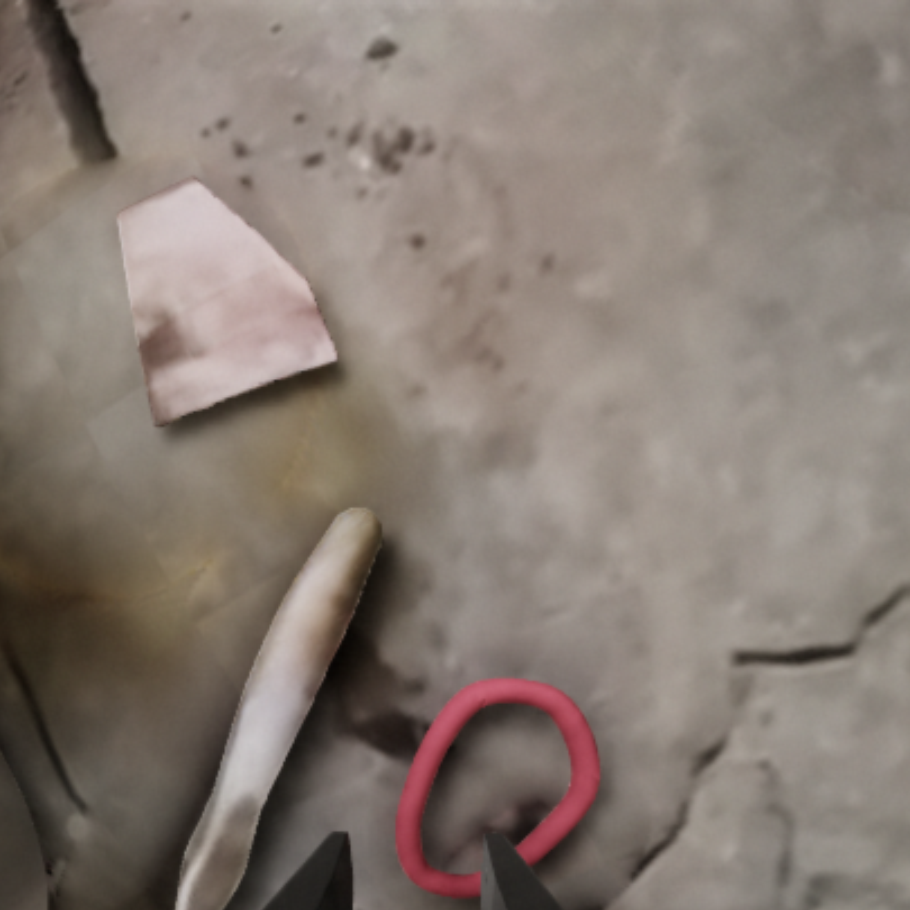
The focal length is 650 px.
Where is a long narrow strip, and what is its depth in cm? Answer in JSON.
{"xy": [261, 715], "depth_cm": 11.0}
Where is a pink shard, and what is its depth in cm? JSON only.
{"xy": [255, 335], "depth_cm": 11.0}
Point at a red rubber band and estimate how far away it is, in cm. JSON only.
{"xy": [410, 857], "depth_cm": 11.8}
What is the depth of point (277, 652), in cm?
11.0
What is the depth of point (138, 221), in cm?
10.6
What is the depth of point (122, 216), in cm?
10.6
